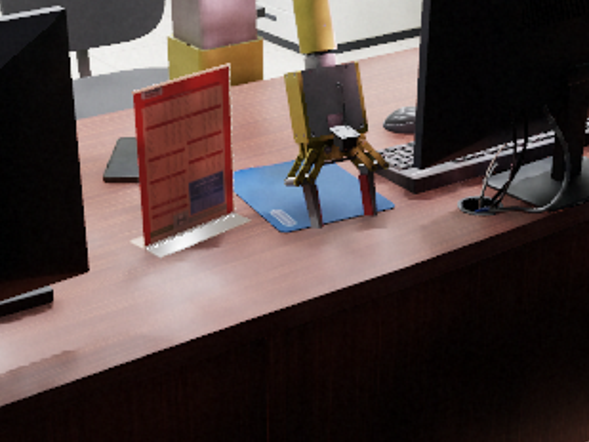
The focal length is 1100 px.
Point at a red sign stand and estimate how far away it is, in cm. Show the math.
Position in the image: (183, 107)
Endpoints: (170, 80), (192, 244)
Apparent size = sqrt((192 - 170)^2 + (244 - 80)^2) = 165 px
Actual size ≈ 21.8 cm
Distance = focal length * actual size / apparent size = 1100 * 21.8 / 165 = 145.3 cm
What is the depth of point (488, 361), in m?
1.54
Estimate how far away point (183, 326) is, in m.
1.23
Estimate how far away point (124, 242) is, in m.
1.42
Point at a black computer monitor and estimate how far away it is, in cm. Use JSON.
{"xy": [485, 50], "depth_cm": 140.8}
